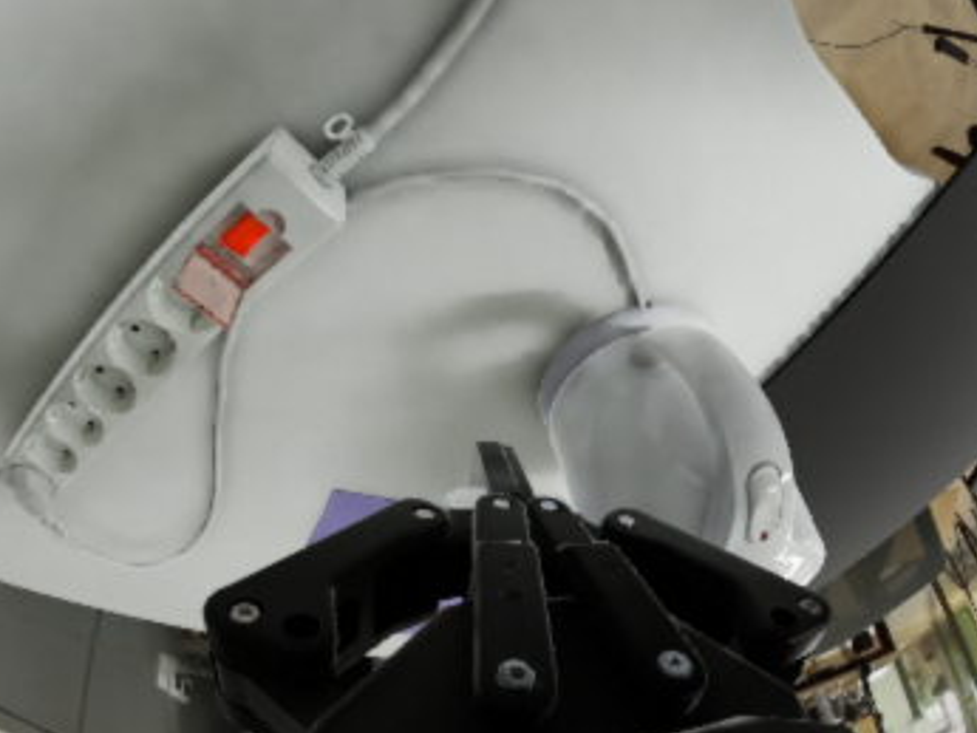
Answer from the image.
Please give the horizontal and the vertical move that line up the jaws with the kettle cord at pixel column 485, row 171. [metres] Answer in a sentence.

To point right at the kettle cord at pixel column 485, row 171, I need to shift 0.013 m to the right and 0.099 m up.

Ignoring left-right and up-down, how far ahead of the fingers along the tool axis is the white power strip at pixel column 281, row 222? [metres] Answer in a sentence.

To be level with the white power strip at pixel column 281, row 222, the gripper must still advance 0.093 m.

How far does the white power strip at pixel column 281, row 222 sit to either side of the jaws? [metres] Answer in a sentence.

The left-right offset of the white power strip at pixel column 281, row 222 with respect to the end effector is 0.080 m to the left.

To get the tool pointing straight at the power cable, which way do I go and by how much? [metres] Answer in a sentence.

Along its own axes, the gripper should go toward the power cable by 0.021 m to the left and 0.133 m up.

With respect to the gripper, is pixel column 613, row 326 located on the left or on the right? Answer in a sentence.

To center on pixel column 613, row 326, the arm must translate right.

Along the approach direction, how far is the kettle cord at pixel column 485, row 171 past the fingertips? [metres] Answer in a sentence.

In the gripper's forward direction, the gap from the tips to the kettle cord at pixel column 485, row 171 measures 0.116 m.

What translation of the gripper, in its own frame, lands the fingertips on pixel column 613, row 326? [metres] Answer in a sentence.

It's 0.102 m to the right, 0.015 m up and 0.165 m forward in the gripper's frame.

